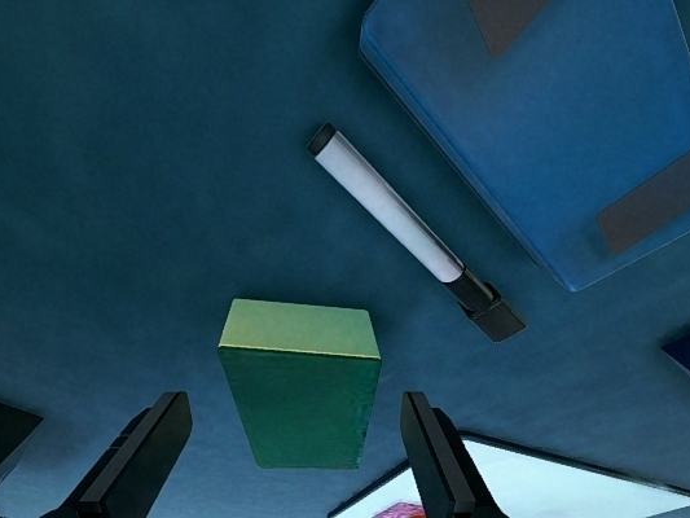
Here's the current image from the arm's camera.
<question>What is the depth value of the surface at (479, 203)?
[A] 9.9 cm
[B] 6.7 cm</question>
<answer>[A]</answer>
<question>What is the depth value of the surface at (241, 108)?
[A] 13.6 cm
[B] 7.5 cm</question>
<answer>[B]</answer>
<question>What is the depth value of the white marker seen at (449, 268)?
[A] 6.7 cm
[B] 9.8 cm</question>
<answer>[B]</answer>
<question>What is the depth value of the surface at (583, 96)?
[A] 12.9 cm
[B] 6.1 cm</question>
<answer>[B]</answer>
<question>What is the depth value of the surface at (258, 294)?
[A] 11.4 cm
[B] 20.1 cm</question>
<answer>[A]</answer>
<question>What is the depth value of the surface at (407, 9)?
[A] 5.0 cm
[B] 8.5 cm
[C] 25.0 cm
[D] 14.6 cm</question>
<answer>[A]</answer>
